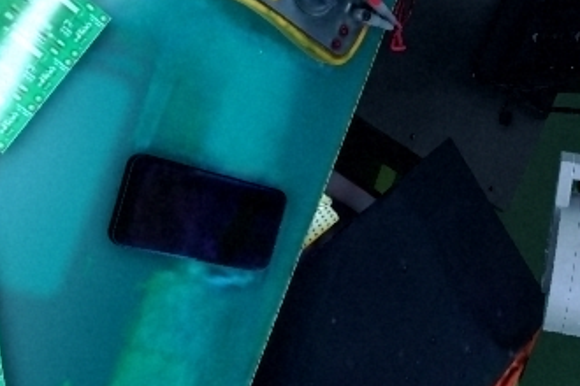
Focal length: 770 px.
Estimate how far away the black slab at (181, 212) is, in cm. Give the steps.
Physical size: about 14.8 cm
Opposite edges: (118, 196), (277, 238)
Apparent size = sqrt((277 - 118)^2 + (238 - 196)^2) = 164 px
Distance from the camera = focal length * physical size / apparent size = 770 * 14.8 / 164 = 69.5 cm
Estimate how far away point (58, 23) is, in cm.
56.5
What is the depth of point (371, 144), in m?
1.27
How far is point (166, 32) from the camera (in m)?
0.63
